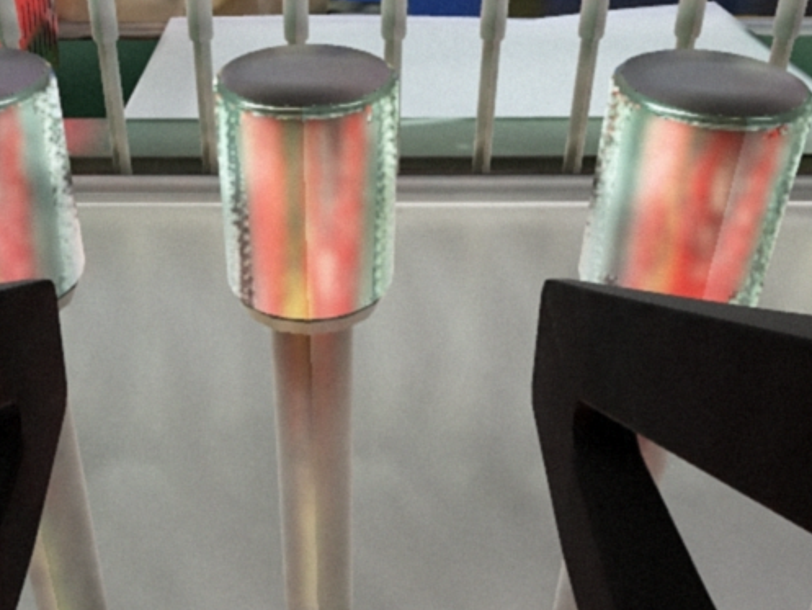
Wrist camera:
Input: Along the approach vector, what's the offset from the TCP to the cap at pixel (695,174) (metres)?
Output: 0.027
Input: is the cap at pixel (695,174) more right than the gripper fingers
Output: yes
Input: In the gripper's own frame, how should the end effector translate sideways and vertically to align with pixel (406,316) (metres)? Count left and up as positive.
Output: [-0.045, -0.153]
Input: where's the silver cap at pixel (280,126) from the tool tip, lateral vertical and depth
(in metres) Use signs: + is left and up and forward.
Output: [0.003, 0.014, 0.030]
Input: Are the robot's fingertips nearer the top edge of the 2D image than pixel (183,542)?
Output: yes
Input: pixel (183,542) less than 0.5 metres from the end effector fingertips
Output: yes
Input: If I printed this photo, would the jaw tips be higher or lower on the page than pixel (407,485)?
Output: higher
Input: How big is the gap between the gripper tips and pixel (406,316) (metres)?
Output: 0.341
